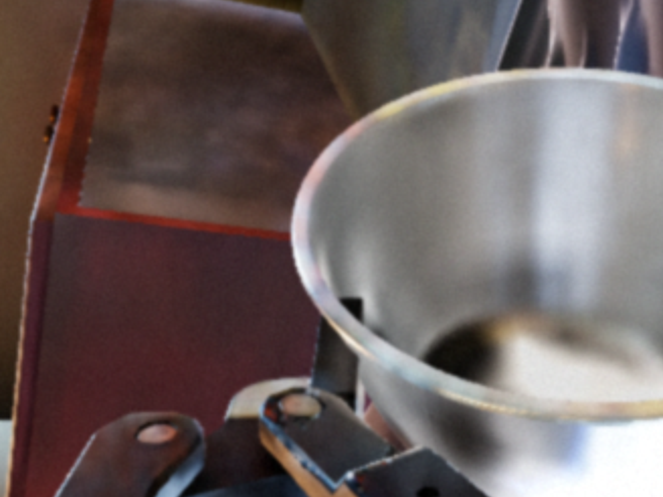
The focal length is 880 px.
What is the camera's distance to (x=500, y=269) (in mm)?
194

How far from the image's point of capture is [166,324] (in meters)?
0.838

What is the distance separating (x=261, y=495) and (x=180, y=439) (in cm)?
1.3

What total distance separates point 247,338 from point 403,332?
2.258ft

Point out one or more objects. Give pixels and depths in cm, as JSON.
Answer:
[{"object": "steel bowl", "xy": [508, 304], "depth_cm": 19.7}]

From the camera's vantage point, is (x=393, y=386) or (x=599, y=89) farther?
(x=599, y=89)

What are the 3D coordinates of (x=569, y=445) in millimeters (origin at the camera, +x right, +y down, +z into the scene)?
(32, 27, 119)

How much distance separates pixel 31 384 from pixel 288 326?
0.830 feet

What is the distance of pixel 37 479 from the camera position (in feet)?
2.976

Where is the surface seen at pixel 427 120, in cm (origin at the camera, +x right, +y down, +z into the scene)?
(1.9, -2.6, 17.6)

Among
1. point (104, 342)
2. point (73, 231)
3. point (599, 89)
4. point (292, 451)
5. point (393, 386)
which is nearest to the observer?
point (292, 451)

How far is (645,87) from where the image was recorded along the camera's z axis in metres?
0.169

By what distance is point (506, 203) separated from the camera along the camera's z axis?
0.622 feet

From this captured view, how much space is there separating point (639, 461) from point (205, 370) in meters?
0.775

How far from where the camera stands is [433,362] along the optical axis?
0.620 feet

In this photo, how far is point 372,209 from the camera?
174 millimetres

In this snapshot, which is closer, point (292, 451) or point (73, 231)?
point (292, 451)

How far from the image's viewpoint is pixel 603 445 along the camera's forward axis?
0.387ft
